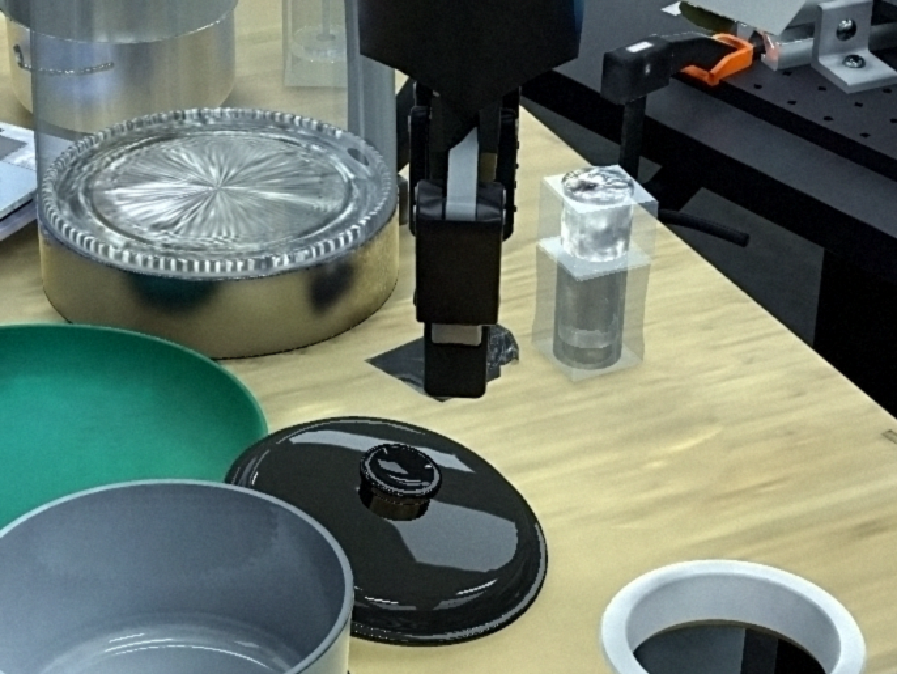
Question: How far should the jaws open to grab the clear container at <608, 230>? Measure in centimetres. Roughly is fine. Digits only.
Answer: 5

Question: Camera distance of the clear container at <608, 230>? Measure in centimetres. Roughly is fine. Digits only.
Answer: 91

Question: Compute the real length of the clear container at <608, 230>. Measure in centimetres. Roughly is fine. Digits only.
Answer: 9

